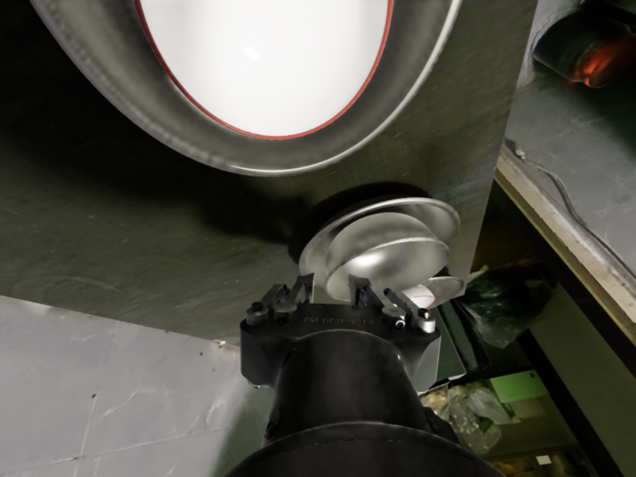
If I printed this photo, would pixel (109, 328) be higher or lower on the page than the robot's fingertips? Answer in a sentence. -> Pixel (109, 328) is lower in the photo.
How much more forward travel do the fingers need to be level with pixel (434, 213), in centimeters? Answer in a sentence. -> For the fingertips to be even with pixel (434, 213), the arm must advance 3.2 centimeters.
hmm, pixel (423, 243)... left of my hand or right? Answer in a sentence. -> Relative to the end effector, pixel (423, 243) falls on the right.
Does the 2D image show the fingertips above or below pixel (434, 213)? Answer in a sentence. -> In the 2D image, the fingertips are below pixel (434, 213).
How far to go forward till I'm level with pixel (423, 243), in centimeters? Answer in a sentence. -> Pixel (423, 243) lies ahead of the gripper tips, along the gripper axis, by 4.7 centimeters.
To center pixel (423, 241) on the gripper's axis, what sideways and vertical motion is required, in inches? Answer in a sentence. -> It's 4.0 inches right and 0.9 inches up in the gripper's frame.
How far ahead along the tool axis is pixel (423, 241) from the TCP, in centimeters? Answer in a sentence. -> The fingertips would draw level with pixel (423, 241) after a forward move of 4.5 centimeters.
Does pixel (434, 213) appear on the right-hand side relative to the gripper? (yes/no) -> Yes.
